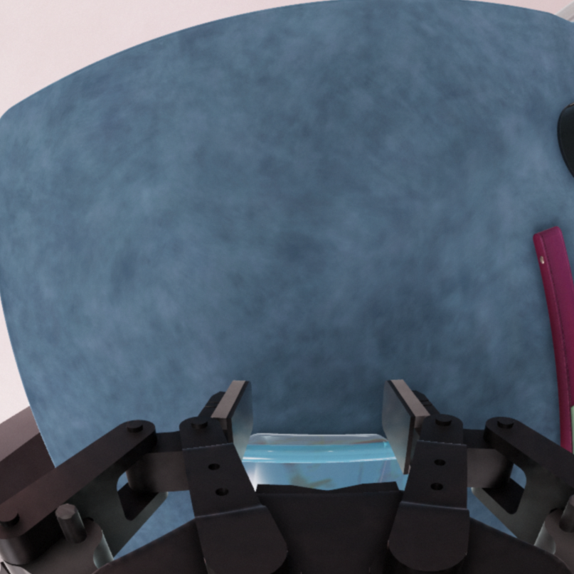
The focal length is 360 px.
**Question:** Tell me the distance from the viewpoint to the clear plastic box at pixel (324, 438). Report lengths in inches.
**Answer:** 8.1

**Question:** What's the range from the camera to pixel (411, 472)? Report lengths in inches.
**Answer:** 2.4

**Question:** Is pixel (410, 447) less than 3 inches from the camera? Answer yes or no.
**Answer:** no

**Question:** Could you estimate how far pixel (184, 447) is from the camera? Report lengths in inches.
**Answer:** 3.2

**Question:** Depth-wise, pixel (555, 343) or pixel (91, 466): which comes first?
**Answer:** pixel (91, 466)

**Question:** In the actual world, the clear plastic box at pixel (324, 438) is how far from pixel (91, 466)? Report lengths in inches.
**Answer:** 6.4

